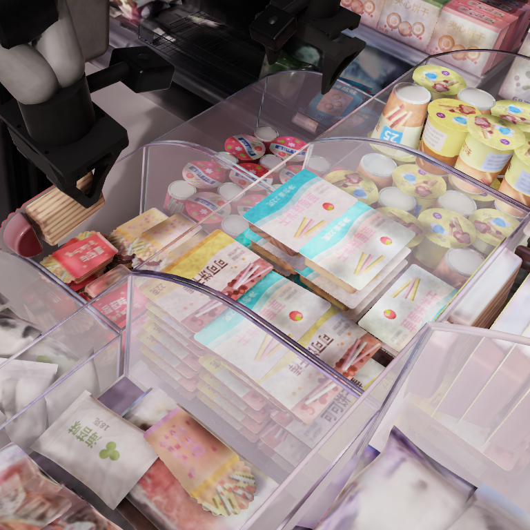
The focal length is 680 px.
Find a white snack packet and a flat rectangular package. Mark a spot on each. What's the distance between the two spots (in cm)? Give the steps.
White snack packet: pixel (83, 434), depth ≈ 63.5 cm
Flat rectangular package: pixel (356, 234), depth ≈ 73.0 cm
Difference in the image plane ≈ 33.9 cm
Depth difference = 73.0 − 63.5 = 9.5 cm
Distance = √(difference in the image plane² + depth difference²) = √(33.9² + 9.5²) = 35.2 cm
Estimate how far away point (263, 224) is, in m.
0.73
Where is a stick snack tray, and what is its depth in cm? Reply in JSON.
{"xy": [41, 216], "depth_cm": 61.0}
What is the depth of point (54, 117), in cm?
52.0
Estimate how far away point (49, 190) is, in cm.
62.3
